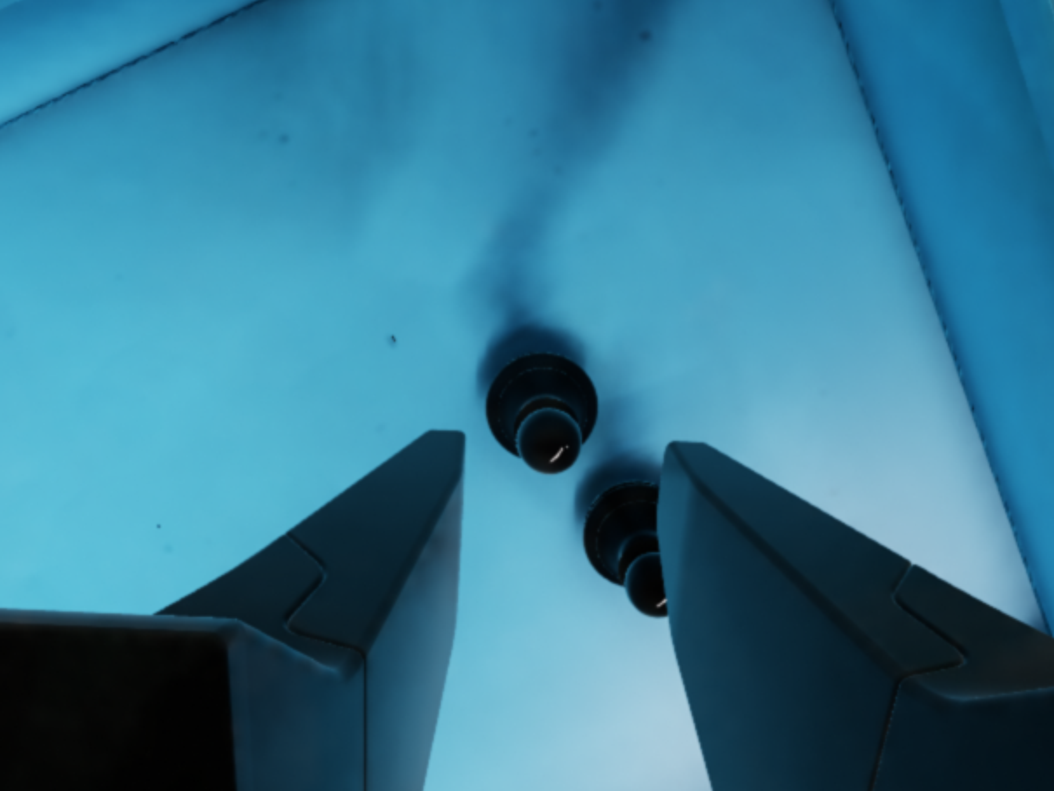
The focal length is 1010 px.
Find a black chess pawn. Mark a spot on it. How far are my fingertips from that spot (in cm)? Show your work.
Where the fingertips would meet: at (561, 482), depth ~ 11.1 cm
Black chess pawn: at (521, 399), depth ~ 13.7 cm
Forward = object depth - fingertip depth = 13.7 - 11.1 = 2.6 cm
Right of the fingertips ~ -0.3 cm
Down from the fingertips ~ -0.9 cm
Straight-line distance = sqrt(forward**2 + right**2 + down**2) = sqrt(2.6**2 + (-0.3)**2 + (-0.9)**2) = 2.8 cm
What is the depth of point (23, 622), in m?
0.036
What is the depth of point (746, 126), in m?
0.138
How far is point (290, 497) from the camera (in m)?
0.151
